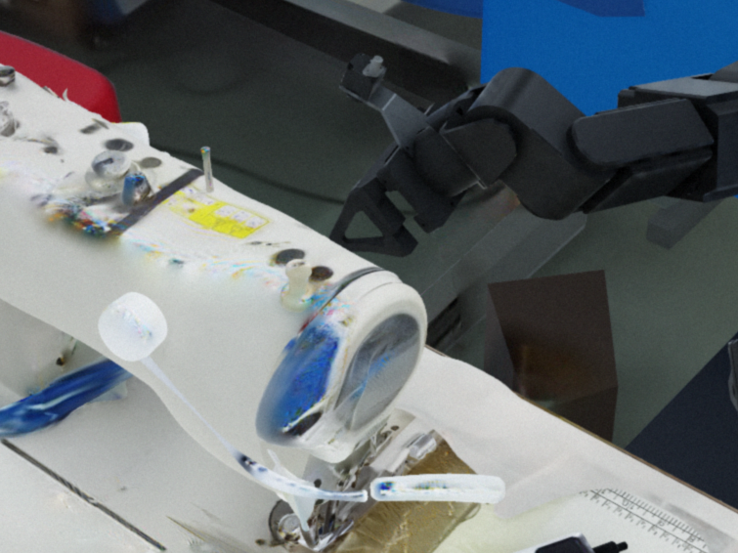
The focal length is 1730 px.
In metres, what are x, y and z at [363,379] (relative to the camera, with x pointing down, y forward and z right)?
(0.066, 1.113, -0.004)

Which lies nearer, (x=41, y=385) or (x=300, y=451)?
(x=300, y=451)

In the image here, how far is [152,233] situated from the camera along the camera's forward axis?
116.3cm

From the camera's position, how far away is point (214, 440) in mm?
1156

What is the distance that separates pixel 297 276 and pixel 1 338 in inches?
13.95

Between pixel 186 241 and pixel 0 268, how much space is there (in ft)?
0.535

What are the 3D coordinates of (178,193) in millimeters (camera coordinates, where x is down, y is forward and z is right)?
(-57, 1195, -132)

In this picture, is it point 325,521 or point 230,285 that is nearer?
point 230,285

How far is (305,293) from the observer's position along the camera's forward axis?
109.1 centimetres

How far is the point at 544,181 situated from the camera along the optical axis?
1279mm

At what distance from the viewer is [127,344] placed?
1118 millimetres

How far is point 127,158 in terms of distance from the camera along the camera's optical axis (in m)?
1.208

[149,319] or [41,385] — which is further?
[41,385]

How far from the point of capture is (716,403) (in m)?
2.099

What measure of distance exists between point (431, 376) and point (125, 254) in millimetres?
329

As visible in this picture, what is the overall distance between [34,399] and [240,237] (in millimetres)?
290

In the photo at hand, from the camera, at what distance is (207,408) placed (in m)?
1.134
